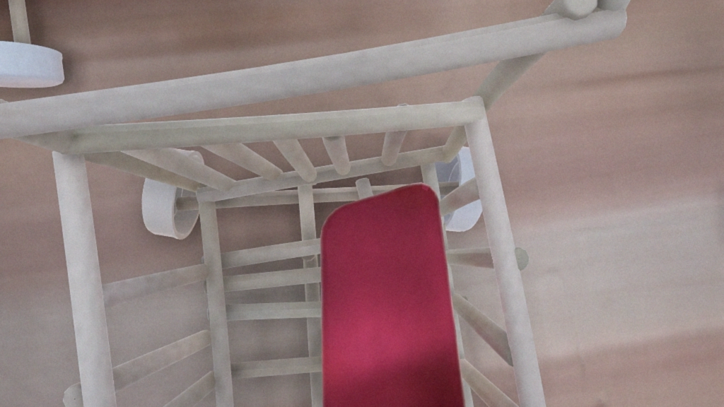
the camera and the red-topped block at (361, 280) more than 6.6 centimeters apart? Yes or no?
Yes.

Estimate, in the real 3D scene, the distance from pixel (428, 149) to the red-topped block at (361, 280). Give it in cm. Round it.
6

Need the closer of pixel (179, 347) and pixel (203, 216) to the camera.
pixel (179, 347)

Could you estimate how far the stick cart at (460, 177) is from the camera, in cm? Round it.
15

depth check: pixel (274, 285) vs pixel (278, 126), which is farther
pixel (274, 285)

